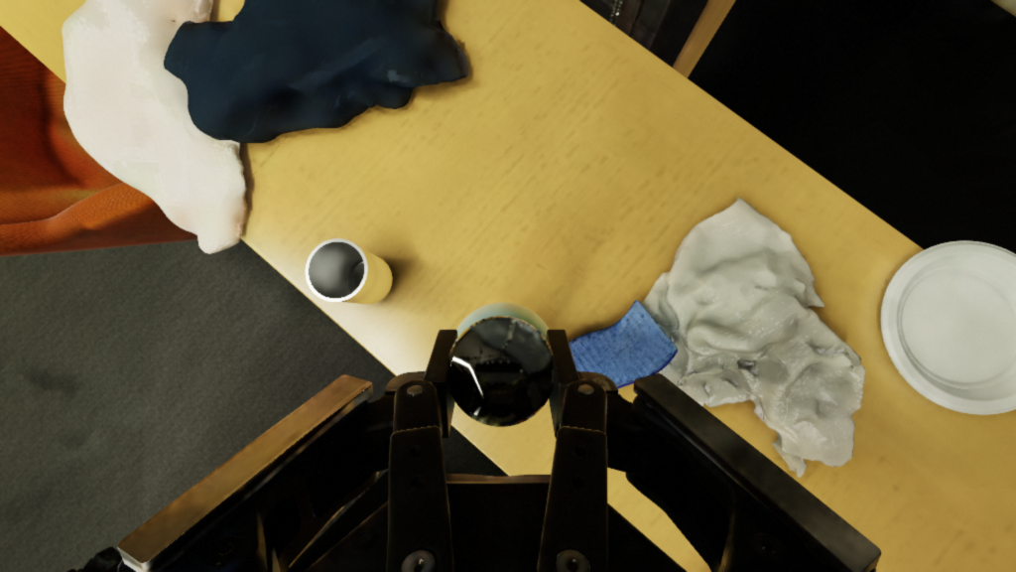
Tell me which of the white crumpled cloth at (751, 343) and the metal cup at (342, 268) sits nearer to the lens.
white crumpled cloth
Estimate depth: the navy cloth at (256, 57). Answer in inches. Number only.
17.3
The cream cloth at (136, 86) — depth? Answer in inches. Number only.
18.7
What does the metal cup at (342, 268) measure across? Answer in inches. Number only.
2.2
